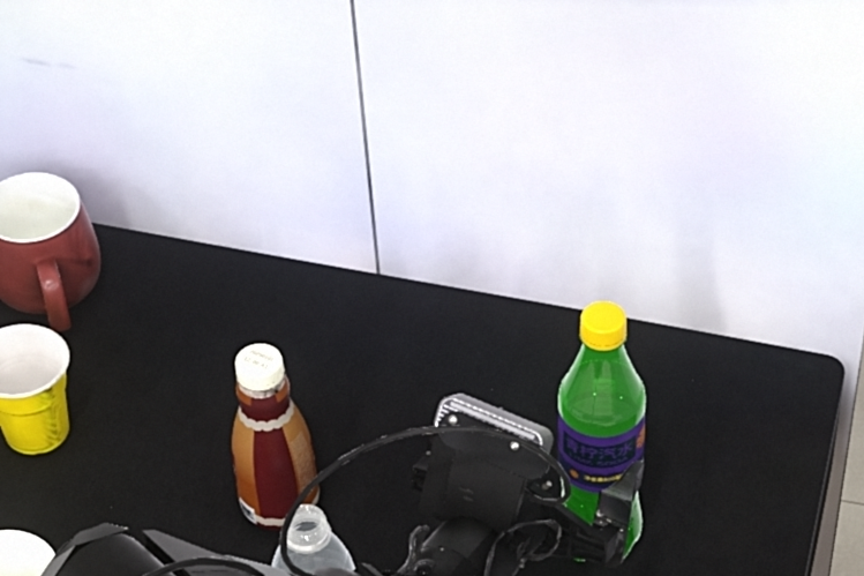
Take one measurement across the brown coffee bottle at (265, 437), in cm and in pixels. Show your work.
Actual span ~ 5.6 cm
Endpoints: (232, 442), (308, 431)
Span in pixels = sqrt((308 - 232)**2 + (442 - 431)**2) = 77 px
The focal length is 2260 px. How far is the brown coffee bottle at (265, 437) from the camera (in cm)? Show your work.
Depth = focal length * actual span / span in pixels = 2260 * 5.6 / 77 = 164.4 cm
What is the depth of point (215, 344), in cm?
182.9
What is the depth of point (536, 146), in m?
1.737
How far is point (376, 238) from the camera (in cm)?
185.6
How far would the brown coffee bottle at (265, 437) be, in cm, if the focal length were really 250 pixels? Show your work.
Depth = focal length * actual span / span in pixels = 250 * 5.6 / 77 = 18.2 cm
